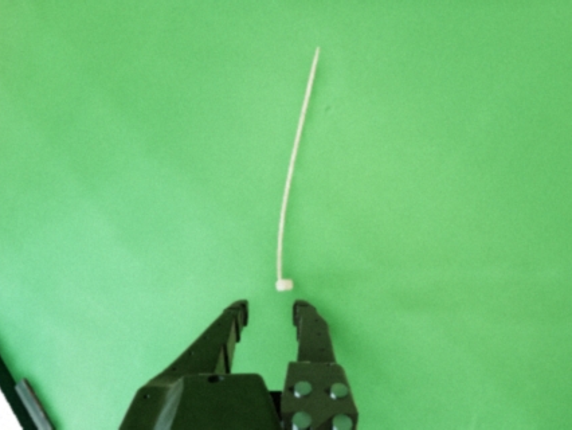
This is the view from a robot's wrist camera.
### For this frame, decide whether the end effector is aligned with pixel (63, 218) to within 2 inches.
no

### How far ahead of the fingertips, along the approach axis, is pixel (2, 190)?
4.1 inches

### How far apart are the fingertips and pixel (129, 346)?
4.6 inches

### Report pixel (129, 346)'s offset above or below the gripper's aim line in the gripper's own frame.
2.2 inches down

